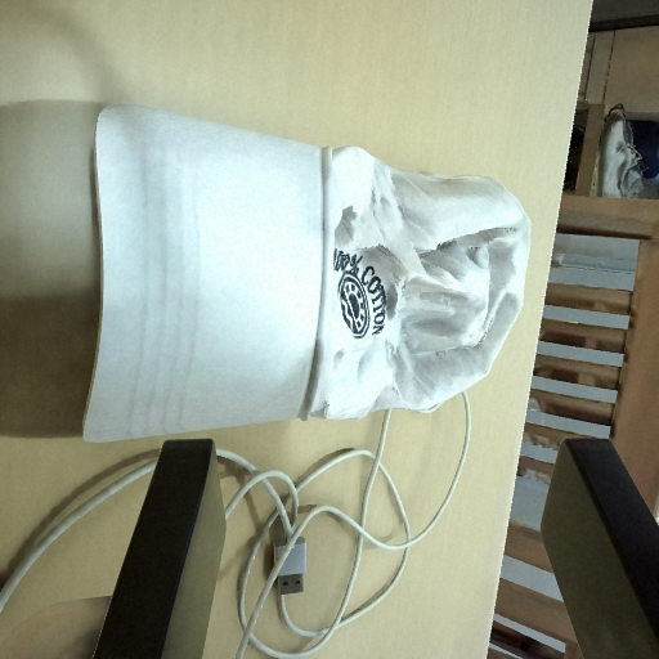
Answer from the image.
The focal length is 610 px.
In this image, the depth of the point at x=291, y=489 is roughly 29.1 centimetres.
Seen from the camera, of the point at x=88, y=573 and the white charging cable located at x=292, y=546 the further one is the white charging cable located at x=292, y=546.
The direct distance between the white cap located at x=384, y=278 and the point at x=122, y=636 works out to 20.5 centimetres.
